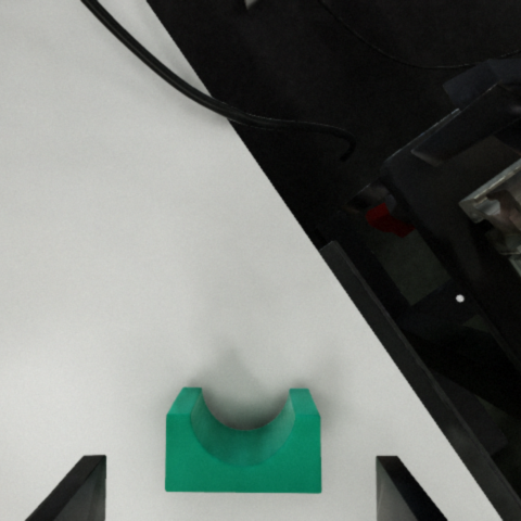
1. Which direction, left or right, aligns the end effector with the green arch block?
Right.
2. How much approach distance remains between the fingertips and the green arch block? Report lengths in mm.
6 mm.
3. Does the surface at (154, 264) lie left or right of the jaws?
Left.
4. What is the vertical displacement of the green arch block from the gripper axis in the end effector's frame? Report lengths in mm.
Down: 5 mm.
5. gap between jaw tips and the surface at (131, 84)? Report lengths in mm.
173 mm.
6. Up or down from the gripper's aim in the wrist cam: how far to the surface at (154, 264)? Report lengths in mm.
Up: 71 mm.
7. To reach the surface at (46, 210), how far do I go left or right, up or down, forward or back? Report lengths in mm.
Left: 97 mm, then up: 98 mm, then forward: 40 mm.
